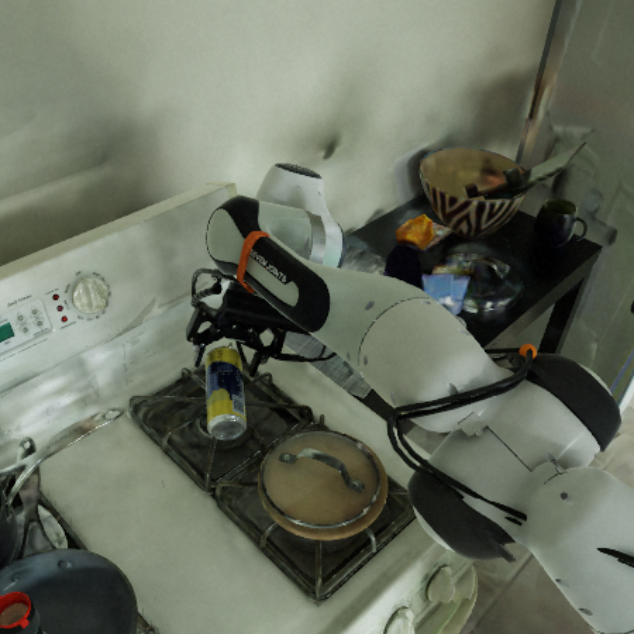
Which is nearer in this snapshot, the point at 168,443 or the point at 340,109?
the point at 168,443

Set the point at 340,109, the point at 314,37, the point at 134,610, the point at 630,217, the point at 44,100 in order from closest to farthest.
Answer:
the point at 134,610
the point at 44,100
the point at 314,37
the point at 340,109
the point at 630,217

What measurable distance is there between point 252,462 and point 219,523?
11.0cm

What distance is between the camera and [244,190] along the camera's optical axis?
1477mm

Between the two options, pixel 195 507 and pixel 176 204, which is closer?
pixel 195 507

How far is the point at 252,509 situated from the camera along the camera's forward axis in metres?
1.01

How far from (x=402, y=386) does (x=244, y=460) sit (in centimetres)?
49.9

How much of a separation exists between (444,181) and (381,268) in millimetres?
356

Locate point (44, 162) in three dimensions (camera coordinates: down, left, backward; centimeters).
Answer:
(-24.7, 43.6, -110.8)

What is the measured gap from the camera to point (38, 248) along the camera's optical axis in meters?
1.18

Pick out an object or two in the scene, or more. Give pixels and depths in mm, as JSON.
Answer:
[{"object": "pepper grinder", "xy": [19, 607], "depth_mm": 707}, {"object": "oven knob", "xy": [92, 286], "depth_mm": 972}, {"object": "frying pan", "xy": [85, 612], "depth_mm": 810}, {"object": "lid", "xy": [319, 465], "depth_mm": 962}]

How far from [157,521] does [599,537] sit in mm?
614

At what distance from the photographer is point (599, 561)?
1.780 feet

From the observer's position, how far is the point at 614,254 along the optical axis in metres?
2.03

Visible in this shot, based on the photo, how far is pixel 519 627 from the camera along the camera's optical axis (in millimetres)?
1802

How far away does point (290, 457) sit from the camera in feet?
3.18

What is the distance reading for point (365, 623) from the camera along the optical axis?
0.87 metres

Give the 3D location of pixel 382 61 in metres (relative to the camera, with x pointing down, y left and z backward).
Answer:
(-0.589, -0.151, -1.602)
